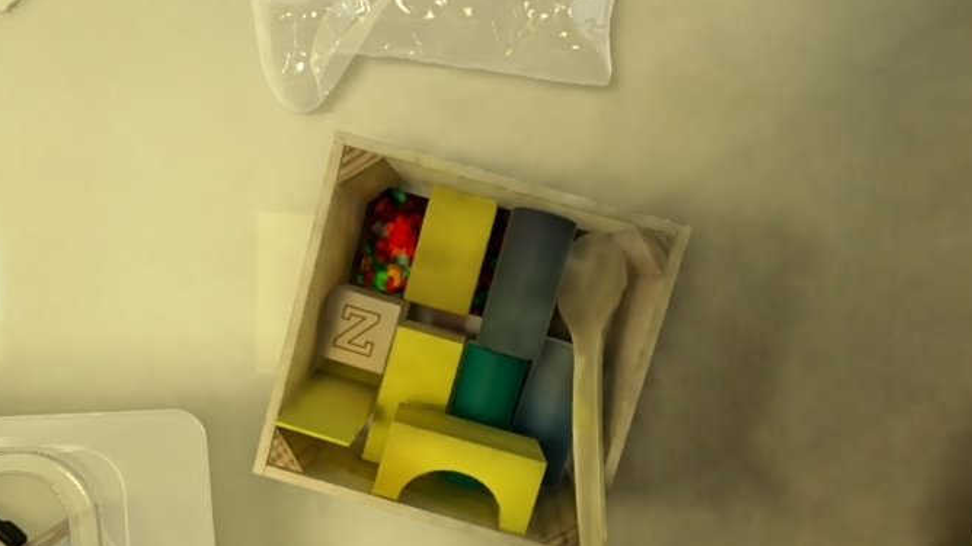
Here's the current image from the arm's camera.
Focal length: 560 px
Does the dark cylinder at 544,240 measure wider than 4.1 cm across? Nope.
Range to the yellow toy block at 424,345? ~23.5 cm.
how long is the dark cylinder at 544,240 ~6.0 cm.
Range to the dark cylinder at 544,240? ~22.4 cm.
Along the viewing direction, how far away is the yellow bridge? ~20.8 cm.
